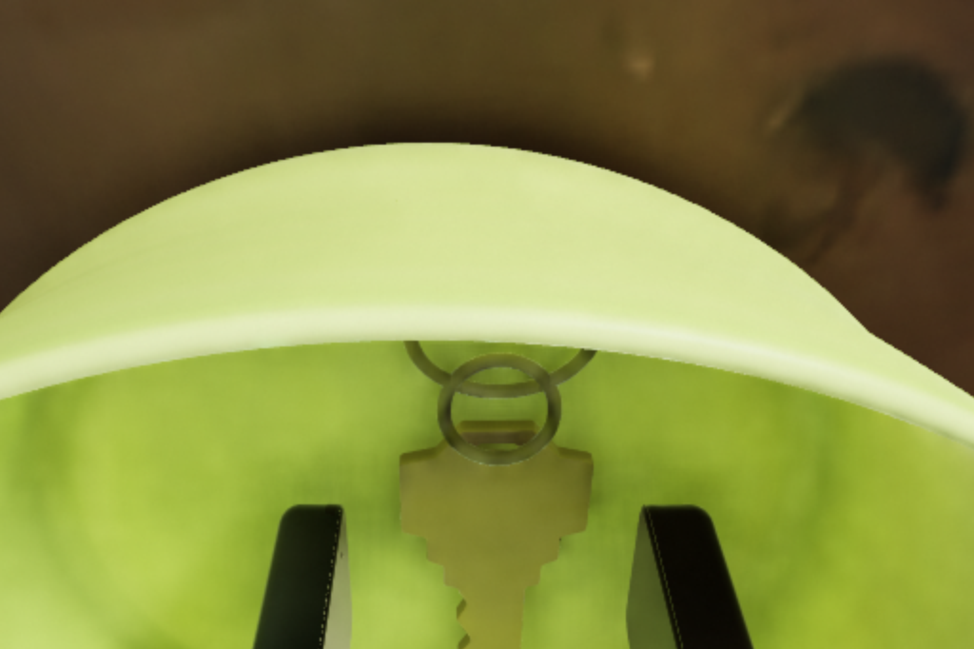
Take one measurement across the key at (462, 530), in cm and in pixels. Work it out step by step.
Physical span ≈ 2.0 cm
Edge pixels: (401, 528), (574, 534)
Span in the image = √((574 - 401)² + (534 - 528)²) = 173 px
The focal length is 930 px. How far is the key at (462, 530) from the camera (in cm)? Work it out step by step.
Distance from the camera = focal length · physical span / span in the image = 930 · 2.0 / 173 = 10.8 cm
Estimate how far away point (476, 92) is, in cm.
8.7
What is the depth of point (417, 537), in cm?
11.3
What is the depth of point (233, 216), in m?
0.065
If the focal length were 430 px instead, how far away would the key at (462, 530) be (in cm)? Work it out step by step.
Distance from the camera = focal length · physical span / span in the image = 430 · 2.0 / 173 = 5.0 cm
